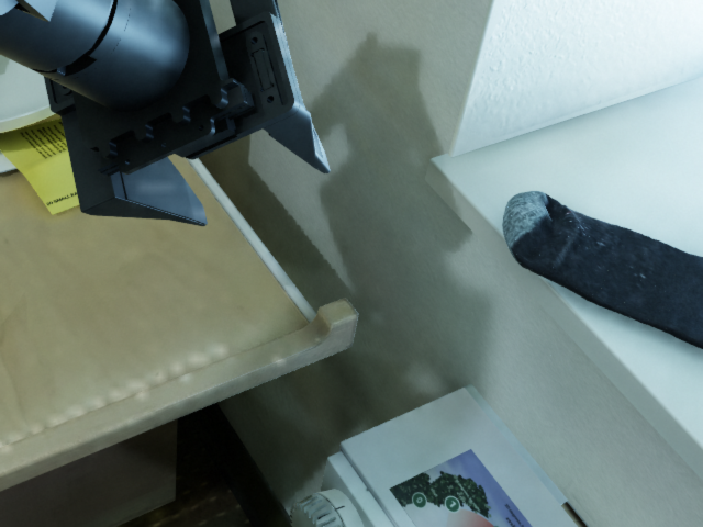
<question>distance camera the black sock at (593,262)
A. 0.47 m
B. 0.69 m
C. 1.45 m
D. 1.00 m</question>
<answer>B</answer>
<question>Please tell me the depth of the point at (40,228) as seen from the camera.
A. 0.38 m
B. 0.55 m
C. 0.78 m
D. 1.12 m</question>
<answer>C</answer>
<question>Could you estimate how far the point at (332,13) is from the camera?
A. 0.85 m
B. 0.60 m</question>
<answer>A</answer>
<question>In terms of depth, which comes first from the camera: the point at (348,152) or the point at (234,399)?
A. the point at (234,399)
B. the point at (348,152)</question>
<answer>B</answer>
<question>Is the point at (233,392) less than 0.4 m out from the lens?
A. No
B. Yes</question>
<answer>A</answer>
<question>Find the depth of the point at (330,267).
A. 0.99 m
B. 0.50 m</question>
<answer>A</answer>
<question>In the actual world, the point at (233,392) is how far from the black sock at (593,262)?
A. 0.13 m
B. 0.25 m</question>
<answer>B</answer>
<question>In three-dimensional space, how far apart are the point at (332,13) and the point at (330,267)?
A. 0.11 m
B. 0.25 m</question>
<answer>B</answer>
